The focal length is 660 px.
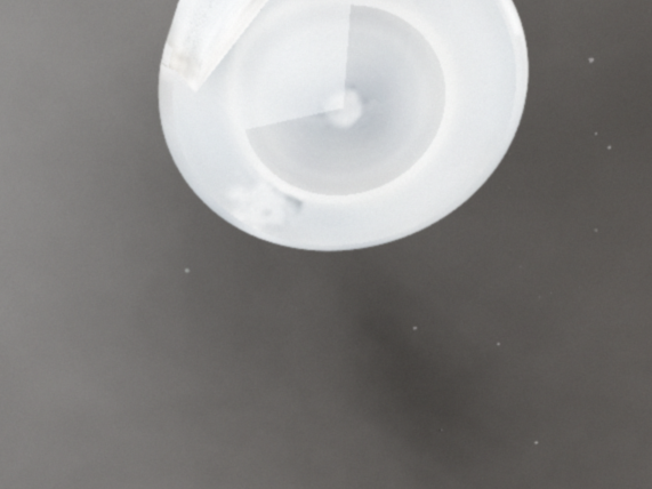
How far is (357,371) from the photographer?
209mm

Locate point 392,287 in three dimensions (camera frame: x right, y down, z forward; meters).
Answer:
(0.018, 0.012, 0.190)

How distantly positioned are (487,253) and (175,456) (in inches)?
4.90

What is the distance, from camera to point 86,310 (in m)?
0.186

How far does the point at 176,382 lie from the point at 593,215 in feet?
0.427

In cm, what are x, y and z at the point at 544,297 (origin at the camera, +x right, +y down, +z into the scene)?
(6.2, 1.5, 19.7)

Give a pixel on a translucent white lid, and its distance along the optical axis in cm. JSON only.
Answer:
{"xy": [343, 55], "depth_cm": 9.8}

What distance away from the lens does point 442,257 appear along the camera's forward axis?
18.6 cm

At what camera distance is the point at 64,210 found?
0.545ft

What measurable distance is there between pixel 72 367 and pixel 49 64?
96mm

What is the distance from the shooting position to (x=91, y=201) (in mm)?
165

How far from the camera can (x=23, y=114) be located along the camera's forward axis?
0.150 metres

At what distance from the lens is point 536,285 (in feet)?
0.638

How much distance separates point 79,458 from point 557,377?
0.523 ft

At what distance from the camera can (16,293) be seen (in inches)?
7.08
